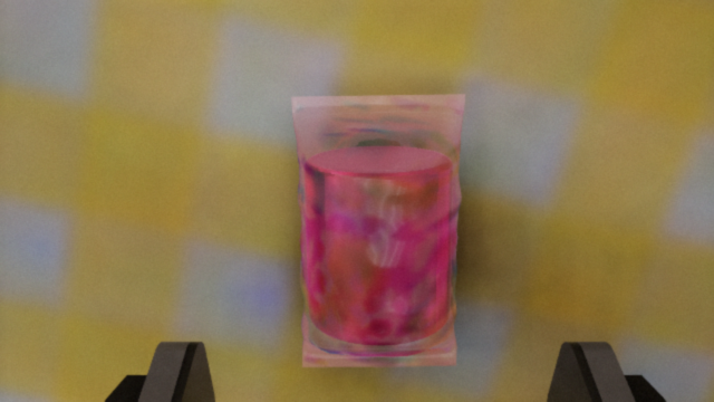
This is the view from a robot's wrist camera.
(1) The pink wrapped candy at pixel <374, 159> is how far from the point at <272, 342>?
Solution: Roughly 66 mm.
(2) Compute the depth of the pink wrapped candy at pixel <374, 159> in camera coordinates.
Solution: Close to 120 mm.
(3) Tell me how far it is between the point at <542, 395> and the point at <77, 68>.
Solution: It's about 139 mm.
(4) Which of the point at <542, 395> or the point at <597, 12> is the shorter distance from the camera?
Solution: The point at <597, 12> is closer.
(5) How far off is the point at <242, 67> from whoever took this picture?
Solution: 145 mm from the camera.
